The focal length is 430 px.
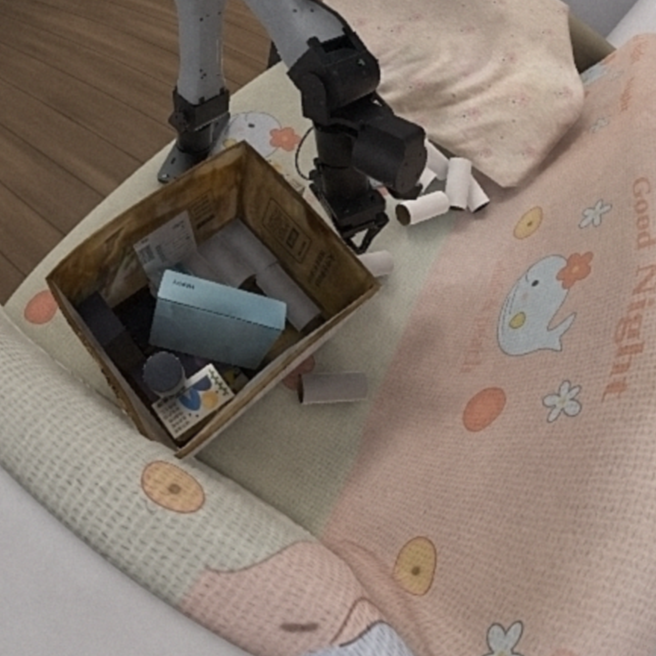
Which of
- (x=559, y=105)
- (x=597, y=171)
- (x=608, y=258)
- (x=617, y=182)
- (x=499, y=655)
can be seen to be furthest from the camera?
(x=559, y=105)

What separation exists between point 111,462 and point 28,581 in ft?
0.47

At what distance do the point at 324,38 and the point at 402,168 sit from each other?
0.499ft

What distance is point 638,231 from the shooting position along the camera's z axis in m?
0.42

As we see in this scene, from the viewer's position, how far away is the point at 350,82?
367 millimetres

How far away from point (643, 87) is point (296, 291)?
78.0cm

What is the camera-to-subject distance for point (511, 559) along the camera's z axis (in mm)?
306

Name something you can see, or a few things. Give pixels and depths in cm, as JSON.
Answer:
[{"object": "small printed box", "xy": [197, 394], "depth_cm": 45.8}, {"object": "sofa cover", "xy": [638, 249], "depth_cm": 40.2}, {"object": "light blue box", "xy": [190, 306], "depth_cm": 46.3}]

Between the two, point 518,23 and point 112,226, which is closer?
point 112,226

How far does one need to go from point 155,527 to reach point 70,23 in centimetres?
208.2

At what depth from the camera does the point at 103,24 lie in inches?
52.55

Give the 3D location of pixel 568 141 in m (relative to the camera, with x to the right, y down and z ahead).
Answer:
(0.492, -0.387, 0.725)

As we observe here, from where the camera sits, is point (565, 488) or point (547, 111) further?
point (547, 111)

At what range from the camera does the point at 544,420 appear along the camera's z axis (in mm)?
397

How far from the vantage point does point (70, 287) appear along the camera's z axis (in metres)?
0.42

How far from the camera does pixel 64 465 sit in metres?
0.28

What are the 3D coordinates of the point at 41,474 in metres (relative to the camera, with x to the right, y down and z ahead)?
(-0.228, 0.114, 0.273)

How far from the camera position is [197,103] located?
1.836ft
